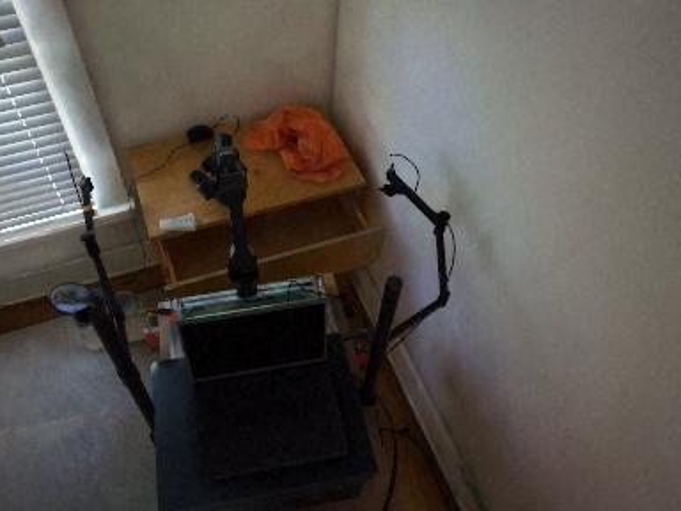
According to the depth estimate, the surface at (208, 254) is 216cm from the camera.
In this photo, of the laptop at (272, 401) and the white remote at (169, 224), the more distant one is the white remote.
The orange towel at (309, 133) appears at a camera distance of 211cm.
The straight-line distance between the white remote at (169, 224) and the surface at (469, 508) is 149cm.
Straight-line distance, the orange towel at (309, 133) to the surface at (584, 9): 119cm.
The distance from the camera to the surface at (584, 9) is 105cm.
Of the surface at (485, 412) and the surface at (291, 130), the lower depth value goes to the surface at (485, 412).
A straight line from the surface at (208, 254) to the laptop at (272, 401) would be 90cm long.
